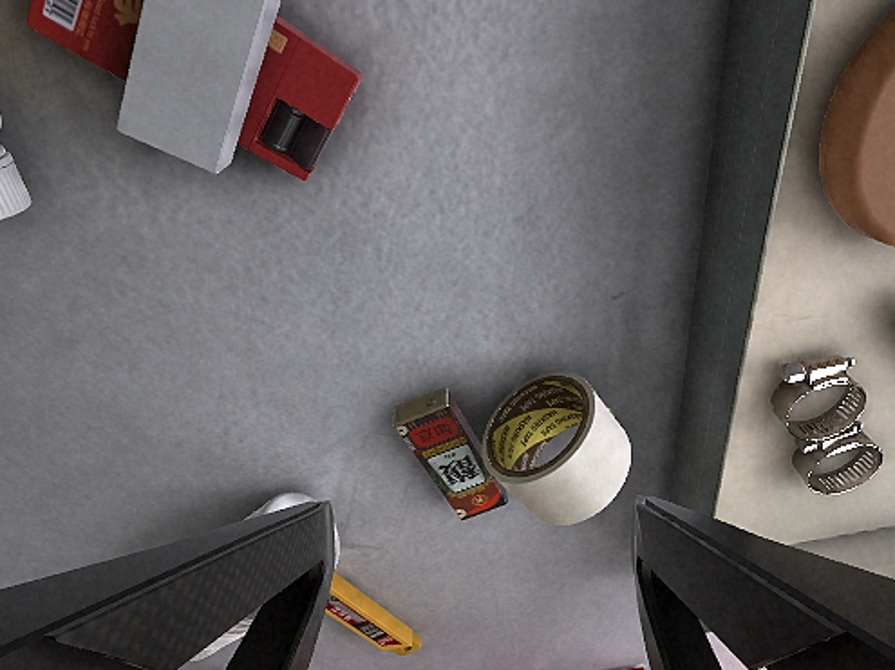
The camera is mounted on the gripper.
Shift needed to aim at the yellow blade case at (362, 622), excluding any forward motion? Spell it out.

left by seventy-four millimetres; down by one hundred forty-six millimetres

how much left or right till im lined up with the white tape roll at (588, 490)
Spell it out.

right by thirty-two millimetres

Identify whether the red patterned box at (438, 446) is left or right of the gripper in the image.

left

Which way is the steel hose clamp at (789, 392) from the fingertips, left or right, and how far? Spell it out.

right by one hundred twenty-four millimetres

Quick one: fingertip distance to the point at (635, 419)? Spell it out.

one hundred forty-eight millimetres

depth of the steel hose clamp at (789, 392)
Spell it out.

two hundred fifteen millimetres

